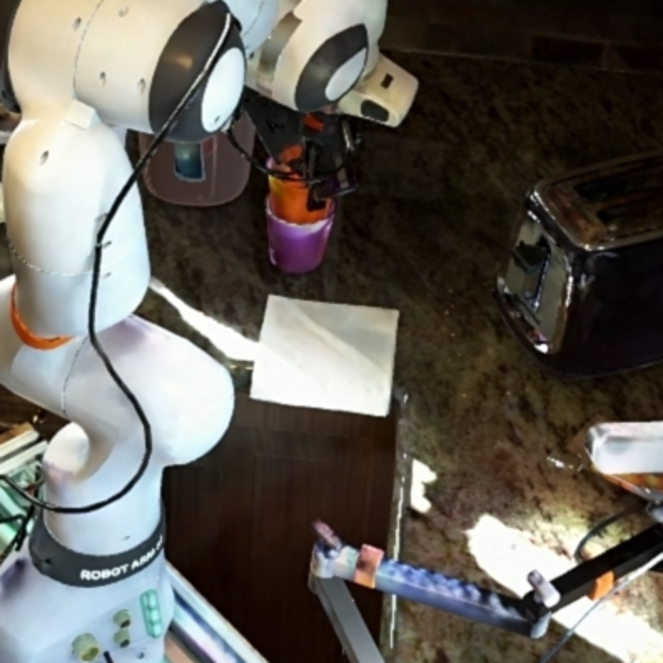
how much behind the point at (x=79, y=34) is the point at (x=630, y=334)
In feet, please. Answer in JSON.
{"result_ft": 2.0}
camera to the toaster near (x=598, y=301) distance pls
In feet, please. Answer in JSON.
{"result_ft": 6.6}
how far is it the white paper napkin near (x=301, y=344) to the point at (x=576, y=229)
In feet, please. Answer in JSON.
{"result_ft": 1.1}
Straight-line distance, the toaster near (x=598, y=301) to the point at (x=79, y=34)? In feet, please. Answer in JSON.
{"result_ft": 2.5}
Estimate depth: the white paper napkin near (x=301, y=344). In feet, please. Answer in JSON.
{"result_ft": 6.9}
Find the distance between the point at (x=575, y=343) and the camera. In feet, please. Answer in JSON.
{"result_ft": 6.7}
